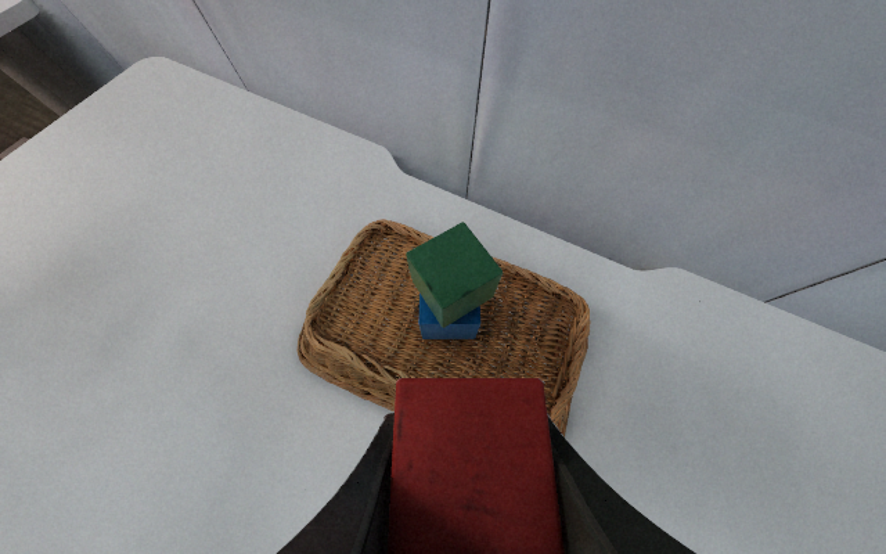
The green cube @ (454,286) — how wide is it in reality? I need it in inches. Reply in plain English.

The real-world width of the green cube @ (454,286) is close to 2.4 inches.

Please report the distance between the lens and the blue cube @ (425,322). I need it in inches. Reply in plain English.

Looking through the camera, the blue cube @ (425,322) is about 10.1 inches away.

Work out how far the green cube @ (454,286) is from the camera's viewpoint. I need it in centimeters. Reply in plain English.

Along the camera's viewing axis, the green cube @ (454,286) is 21.5 centimeters out.

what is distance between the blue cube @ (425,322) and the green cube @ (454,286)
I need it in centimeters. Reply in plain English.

The Euclidean distance from the blue cube @ (425,322) to the green cube @ (454,286) measures 5.5 centimeters.

